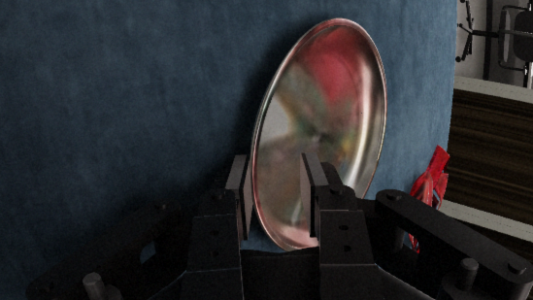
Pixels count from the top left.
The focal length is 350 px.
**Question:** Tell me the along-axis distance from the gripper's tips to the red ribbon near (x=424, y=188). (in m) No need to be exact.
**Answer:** 0.16

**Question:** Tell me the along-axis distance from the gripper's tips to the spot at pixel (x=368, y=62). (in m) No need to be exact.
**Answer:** 0.08

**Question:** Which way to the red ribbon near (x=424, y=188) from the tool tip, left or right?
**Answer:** right

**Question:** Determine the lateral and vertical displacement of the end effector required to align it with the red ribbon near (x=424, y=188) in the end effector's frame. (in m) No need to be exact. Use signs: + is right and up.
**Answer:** 0.15, -0.09

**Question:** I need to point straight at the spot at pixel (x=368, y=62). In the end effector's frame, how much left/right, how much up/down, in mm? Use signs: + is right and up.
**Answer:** 61, 43

